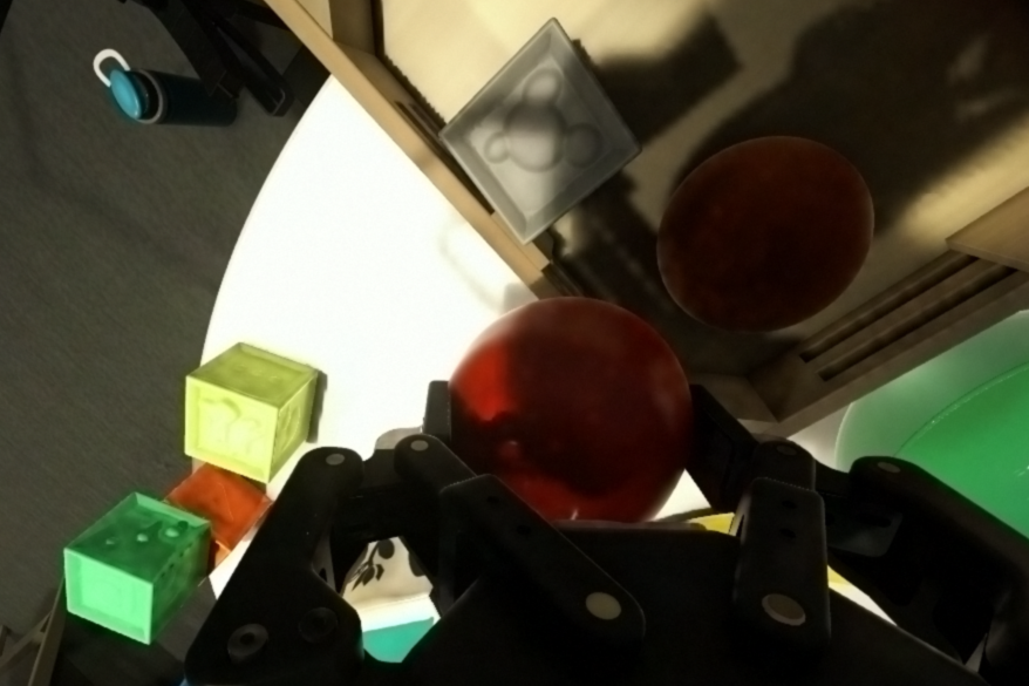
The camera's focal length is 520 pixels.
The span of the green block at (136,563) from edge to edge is 0.080 metres.
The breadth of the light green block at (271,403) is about 0.082 metres.
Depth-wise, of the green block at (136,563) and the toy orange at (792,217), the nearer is the toy orange.
